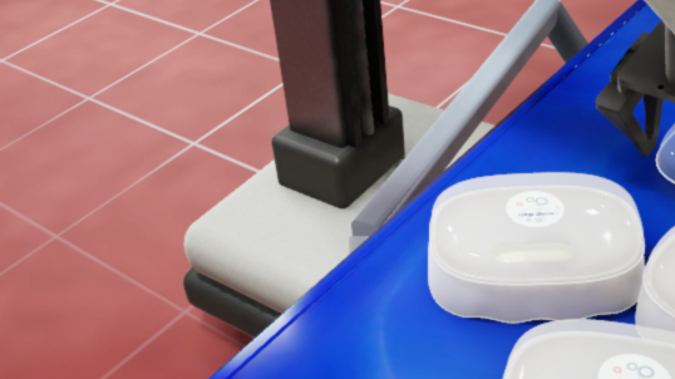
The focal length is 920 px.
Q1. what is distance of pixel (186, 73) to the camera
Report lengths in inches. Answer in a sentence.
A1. Relative to the camera, pixel (186, 73) sits at a depth of 81.9 inches.

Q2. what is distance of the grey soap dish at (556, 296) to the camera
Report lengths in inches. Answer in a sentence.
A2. Relative to the camera, the grey soap dish at (556, 296) sits at a depth of 22.0 inches.

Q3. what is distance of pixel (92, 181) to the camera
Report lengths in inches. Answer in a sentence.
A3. Relative to the camera, pixel (92, 181) sits at a depth of 69.8 inches.

